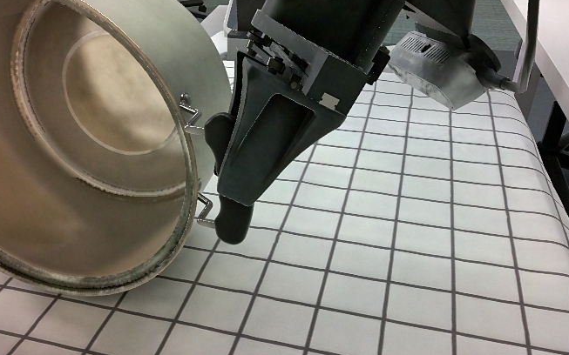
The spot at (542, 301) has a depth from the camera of 15.5in.
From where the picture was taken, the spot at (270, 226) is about 18.3in away.
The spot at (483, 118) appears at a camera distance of 25.3in.
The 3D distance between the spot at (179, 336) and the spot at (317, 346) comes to 3.7in.
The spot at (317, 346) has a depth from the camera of 14.1in.
